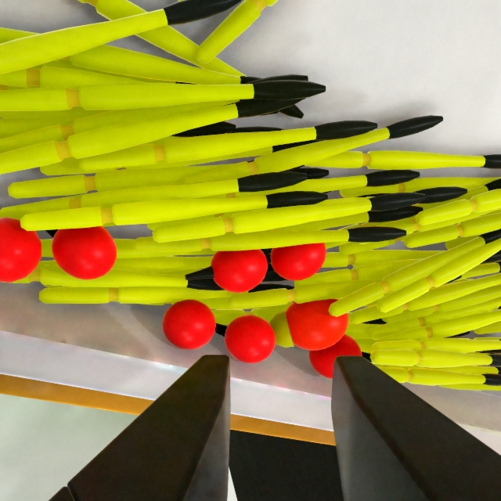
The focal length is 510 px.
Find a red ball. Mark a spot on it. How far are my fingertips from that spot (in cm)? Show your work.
Where the fingertips would meet: at (280, 386), depth ≈ 8.0 cm
Red ball: at (192, 329), depth ≈ 10.9 cm
Ahead = object depth - fingertip depth = 10.9 - 8.0 = 2.9 cm
Right of the fingertips ≈ -1.7 cm
Down from the fingertips ≈ -0.4 cm
Straight-line distance = sqrt(ahead^2 + right^2 + down^2) = sqrt(2.9^2 + (-1.7)^2 + (-0.4)^2) = 3.4 cm
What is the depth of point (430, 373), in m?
0.14
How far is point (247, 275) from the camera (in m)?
0.11
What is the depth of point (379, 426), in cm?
5.5
